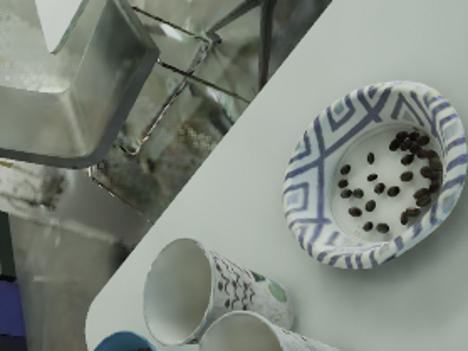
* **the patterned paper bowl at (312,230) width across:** 14.9 cm
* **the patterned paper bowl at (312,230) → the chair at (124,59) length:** 122.7 cm
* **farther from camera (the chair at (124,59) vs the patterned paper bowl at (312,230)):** the chair
